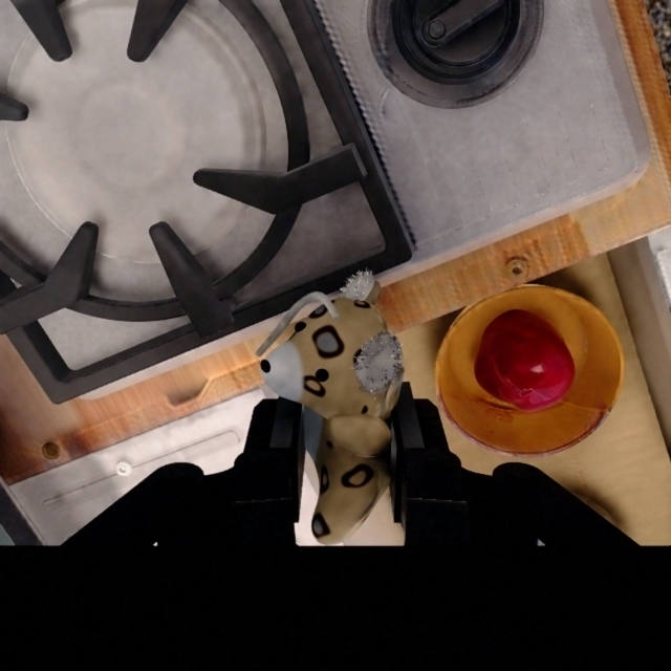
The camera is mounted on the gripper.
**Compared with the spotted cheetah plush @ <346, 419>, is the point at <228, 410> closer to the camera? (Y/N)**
N

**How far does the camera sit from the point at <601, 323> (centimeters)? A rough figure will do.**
I'd say 31cm.

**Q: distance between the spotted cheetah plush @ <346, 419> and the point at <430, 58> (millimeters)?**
102mm

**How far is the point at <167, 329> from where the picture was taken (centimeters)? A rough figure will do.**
The depth is 24cm.

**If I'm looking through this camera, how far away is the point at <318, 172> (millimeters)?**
204mm.

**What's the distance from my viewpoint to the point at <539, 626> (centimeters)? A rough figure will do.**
Around 3cm.

